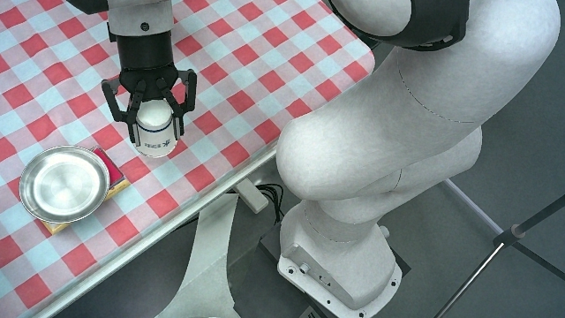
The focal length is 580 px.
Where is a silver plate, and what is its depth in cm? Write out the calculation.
Pixel: (48, 186)
Endpoints: (18, 184), (110, 184)
Apparent size = 110 − 18 = 92 px
Real size ≈ 14.1 cm
Distance from the camera = focal length × real size / apparent size = 580 × 14.1 / 92 = 88.9 cm
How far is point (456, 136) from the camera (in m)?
0.534
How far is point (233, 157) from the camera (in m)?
1.054
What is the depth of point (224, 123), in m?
1.085
